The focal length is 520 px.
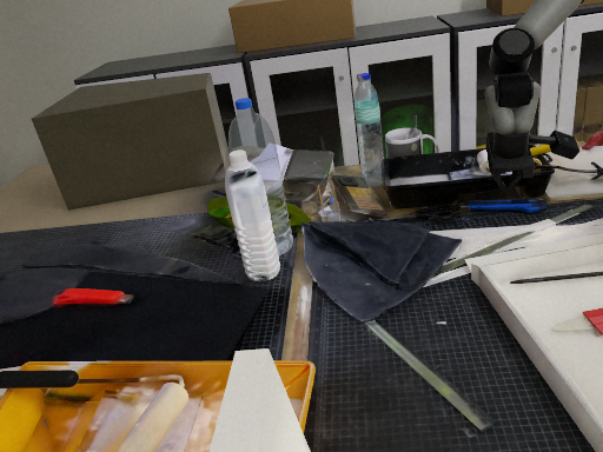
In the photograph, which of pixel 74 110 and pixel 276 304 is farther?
pixel 74 110

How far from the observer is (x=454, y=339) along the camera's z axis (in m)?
0.712

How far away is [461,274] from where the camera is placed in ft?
2.740

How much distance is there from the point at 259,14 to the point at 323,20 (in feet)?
0.939

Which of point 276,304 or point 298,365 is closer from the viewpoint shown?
point 298,365

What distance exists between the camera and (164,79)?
54.87 inches

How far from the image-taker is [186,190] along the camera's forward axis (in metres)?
1.330

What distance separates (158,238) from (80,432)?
19.58 inches

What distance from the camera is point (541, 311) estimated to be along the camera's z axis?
0.729m

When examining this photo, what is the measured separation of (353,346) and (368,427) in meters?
0.138

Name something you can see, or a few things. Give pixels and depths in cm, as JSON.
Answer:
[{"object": "water bottle", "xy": [370, 148], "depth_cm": 112.9}, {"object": "blue utility knife", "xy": [521, 206], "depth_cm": 96.8}, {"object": "grey-brown carton", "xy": [106, 152], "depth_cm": 127.0}, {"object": "white ribbed bottle", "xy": [238, 188], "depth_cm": 81.7}, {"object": "dark grey cloth", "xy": [352, 274], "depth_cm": 85.2}]

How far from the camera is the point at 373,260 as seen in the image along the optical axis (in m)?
0.864

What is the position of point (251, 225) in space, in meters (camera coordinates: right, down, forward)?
(-0.080, -0.001, 0.845)

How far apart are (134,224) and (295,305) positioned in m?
0.522

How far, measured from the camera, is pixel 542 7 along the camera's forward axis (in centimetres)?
82.5

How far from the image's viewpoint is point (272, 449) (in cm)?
33.0

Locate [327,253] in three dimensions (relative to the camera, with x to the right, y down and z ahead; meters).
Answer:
(0.046, 0.047, 0.905)

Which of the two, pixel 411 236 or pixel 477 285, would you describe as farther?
pixel 411 236
